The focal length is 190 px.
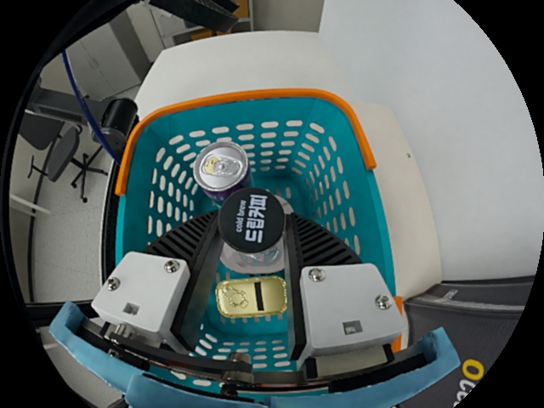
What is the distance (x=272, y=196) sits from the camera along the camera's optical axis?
108 mm

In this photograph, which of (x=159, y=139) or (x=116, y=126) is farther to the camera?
(x=116, y=126)

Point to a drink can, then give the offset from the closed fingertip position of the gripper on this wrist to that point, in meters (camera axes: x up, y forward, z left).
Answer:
[210, 168], offset (0.049, 0.044, 0.048)

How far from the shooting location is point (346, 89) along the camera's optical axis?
22.58 inches

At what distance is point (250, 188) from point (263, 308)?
0.625 ft

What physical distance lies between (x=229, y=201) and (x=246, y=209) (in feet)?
0.04

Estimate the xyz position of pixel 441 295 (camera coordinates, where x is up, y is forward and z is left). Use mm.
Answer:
(-173, 223, -322)

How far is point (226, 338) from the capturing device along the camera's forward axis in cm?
24.1

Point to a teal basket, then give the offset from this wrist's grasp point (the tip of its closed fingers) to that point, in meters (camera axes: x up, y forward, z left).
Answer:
(348, 130), offset (0.096, 0.055, -0.096)

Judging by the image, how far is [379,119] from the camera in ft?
1.29

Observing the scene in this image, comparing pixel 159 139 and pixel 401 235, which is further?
pixel 401 235

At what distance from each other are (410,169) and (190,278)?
18.38 inches

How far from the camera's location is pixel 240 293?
23.1cm

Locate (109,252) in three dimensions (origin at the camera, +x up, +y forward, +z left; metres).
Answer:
(-0.110, 0.302, 0.366)

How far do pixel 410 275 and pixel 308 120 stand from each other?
342mm

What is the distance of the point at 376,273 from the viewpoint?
0.215 feet

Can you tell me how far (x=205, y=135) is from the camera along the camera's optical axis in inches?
9.01

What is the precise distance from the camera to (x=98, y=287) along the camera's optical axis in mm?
991

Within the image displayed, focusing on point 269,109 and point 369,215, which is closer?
point 369,215
